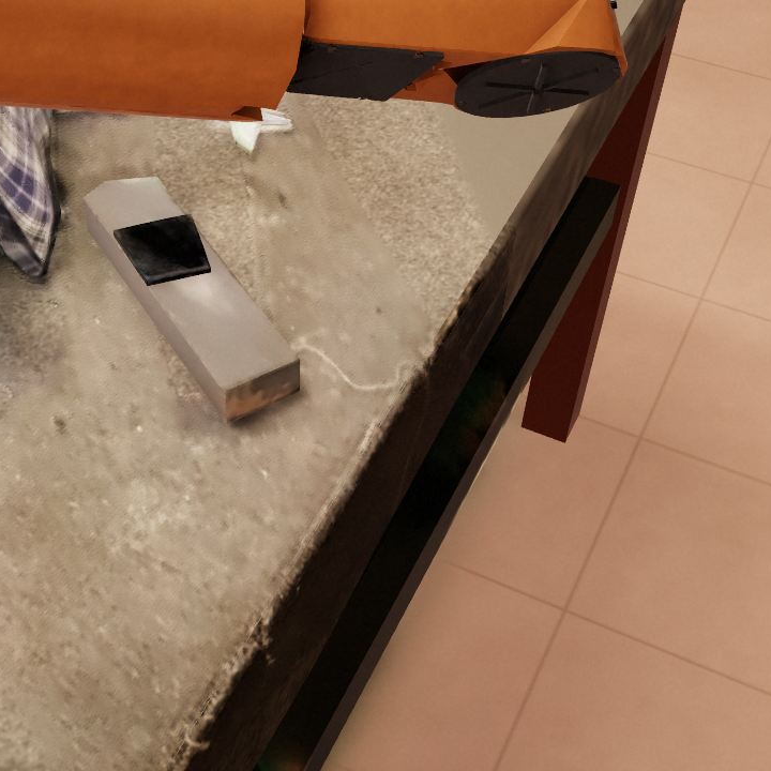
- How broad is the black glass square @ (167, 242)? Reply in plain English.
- Something like 45 mm.
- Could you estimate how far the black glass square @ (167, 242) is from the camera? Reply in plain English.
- 786 mm.
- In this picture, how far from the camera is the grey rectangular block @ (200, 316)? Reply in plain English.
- That's 750 mm.
